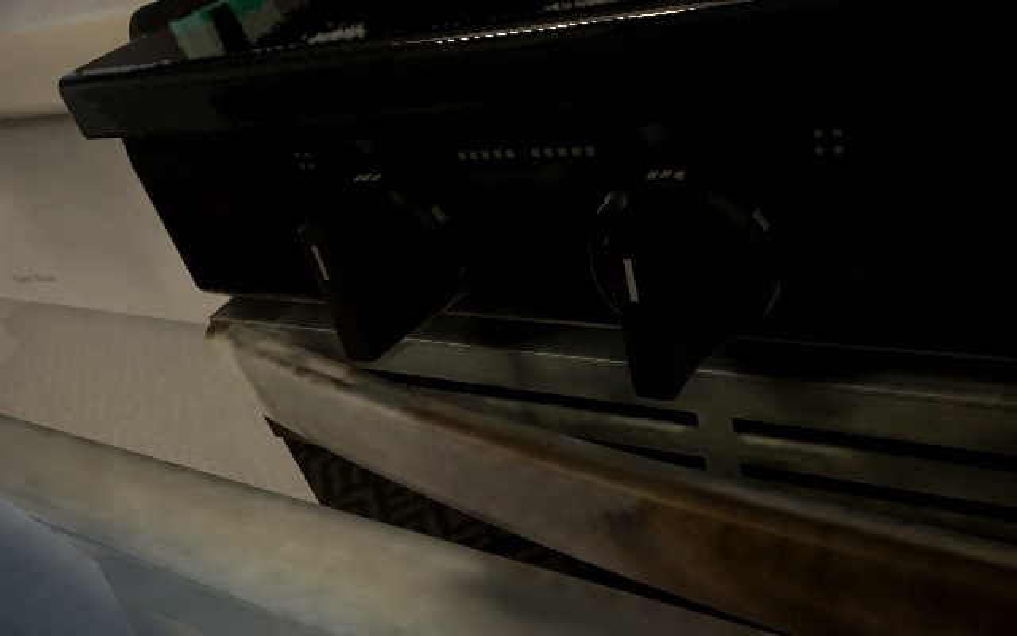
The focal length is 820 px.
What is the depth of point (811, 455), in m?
0.249
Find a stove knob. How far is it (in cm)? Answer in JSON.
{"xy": [402, 239], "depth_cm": 24.9}
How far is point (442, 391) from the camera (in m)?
0.315
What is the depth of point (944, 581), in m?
0.179
